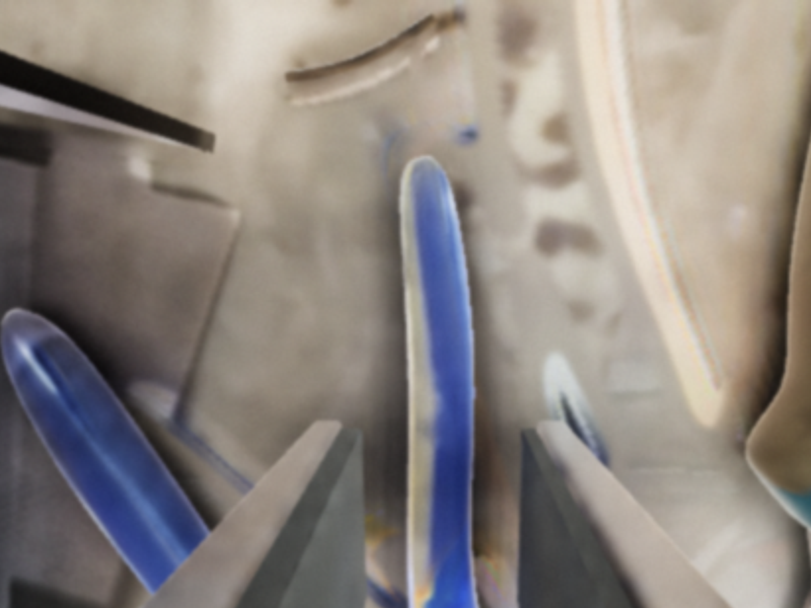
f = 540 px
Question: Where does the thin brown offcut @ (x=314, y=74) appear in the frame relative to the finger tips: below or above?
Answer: Above.

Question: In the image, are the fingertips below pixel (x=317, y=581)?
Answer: No.

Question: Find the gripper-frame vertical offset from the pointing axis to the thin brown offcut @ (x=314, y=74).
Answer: Up: 66mm.

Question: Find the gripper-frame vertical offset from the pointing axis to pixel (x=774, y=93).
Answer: Up: 62mm.

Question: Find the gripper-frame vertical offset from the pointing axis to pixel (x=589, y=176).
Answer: Up: 51mm.

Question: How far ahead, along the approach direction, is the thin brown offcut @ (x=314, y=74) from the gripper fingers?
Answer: 11mm.

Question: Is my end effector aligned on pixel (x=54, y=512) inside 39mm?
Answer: No.

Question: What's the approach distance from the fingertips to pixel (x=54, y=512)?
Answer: 21mm.

